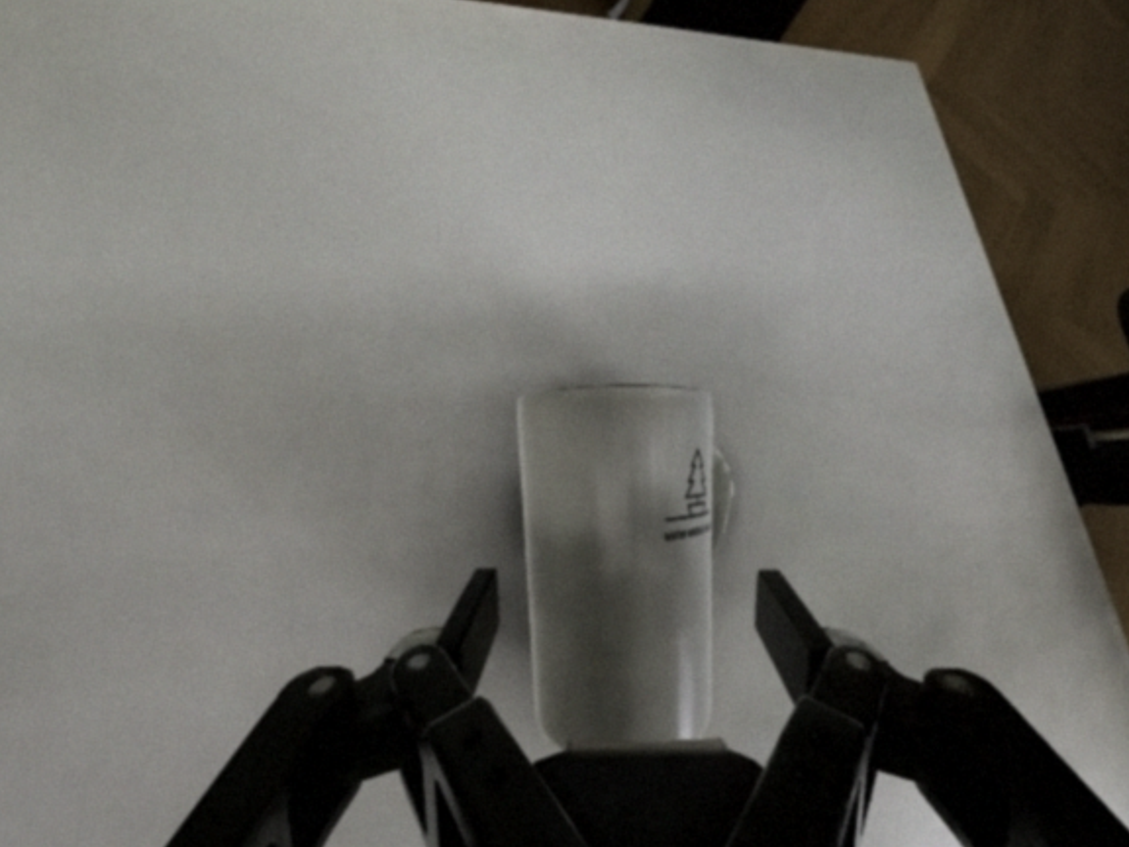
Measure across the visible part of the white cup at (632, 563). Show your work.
Physical size ≈ 7.1 cm
Endpoints: (527, 570), (713, 559)
Size in pixels = sqrt((713 - 527)^2 + (570 - 559)^2) = 186 px
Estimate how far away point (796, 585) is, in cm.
24.3
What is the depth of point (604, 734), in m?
0.142
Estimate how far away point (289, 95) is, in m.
0.229
